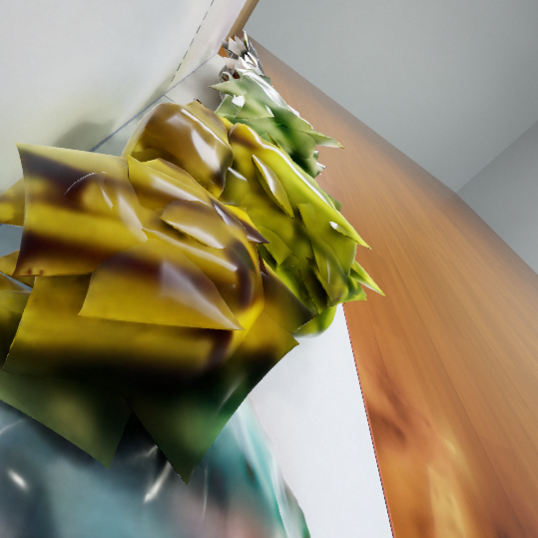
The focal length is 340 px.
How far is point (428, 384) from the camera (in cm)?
77.6
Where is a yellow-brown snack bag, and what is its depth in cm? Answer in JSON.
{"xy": [189, 347], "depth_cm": 13.4}
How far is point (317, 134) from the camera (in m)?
0.419
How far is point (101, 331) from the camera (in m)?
0.119
